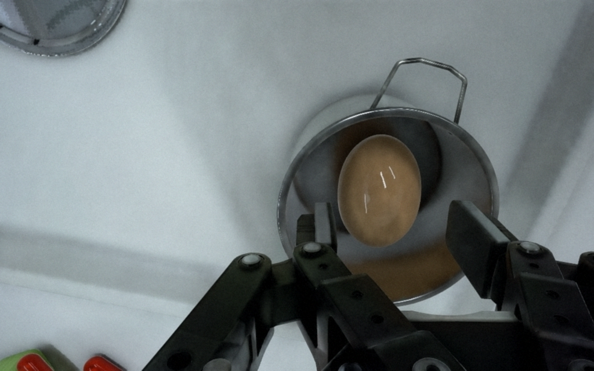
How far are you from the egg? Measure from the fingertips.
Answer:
3.2 cm away.
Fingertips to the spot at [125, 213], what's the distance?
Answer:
Distance is 16.9 cm.
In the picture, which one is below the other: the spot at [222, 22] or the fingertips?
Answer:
The fingertips appear below the spot at [222, 22] in the picture.
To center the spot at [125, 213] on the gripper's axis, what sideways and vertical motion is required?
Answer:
The gripper should go 15.0 cm left and 3.1 cm down.
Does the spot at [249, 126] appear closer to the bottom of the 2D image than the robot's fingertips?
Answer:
No.
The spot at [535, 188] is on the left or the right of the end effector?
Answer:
It's right for the spot at [535, 188].
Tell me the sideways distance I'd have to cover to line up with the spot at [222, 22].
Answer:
Should be 8.0 cm left.
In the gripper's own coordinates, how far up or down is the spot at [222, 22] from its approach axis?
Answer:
Move 8.1 cm up.
